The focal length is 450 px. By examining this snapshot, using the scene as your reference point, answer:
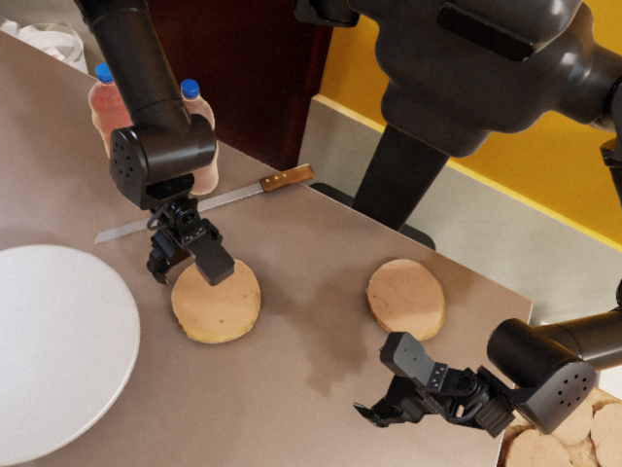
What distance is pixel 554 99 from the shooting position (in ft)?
2.02

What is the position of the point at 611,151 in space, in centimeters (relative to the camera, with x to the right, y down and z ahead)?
(42.6, -11.6, 62.3)

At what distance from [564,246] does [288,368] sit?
1.20 meters

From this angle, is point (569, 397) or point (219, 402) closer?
point (569, 397)

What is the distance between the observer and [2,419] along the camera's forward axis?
23.85 inches

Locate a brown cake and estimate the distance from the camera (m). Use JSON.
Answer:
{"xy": [396, 301], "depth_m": 0.888}

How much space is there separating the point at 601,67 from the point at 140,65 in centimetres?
60.1

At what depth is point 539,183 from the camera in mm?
1405

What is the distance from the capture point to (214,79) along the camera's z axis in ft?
5.99

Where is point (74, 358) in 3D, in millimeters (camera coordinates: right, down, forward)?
(-336, 178, 652)

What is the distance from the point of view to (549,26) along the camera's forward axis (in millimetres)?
455

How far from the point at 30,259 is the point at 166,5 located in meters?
1.26

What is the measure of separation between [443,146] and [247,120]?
51.26 inches

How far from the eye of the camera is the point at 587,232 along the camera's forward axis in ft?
4.78

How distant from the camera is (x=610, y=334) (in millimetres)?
599

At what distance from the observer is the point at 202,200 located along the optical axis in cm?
94.8

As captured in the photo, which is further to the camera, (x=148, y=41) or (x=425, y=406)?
(x=425, y=406)

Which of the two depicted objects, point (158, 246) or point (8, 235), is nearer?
point (158, 246)

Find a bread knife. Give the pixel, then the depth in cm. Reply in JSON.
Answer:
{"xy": [290, 179], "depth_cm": 99.2}

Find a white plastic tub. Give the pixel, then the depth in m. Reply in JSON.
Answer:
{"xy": [78, 62], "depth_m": 1.858}
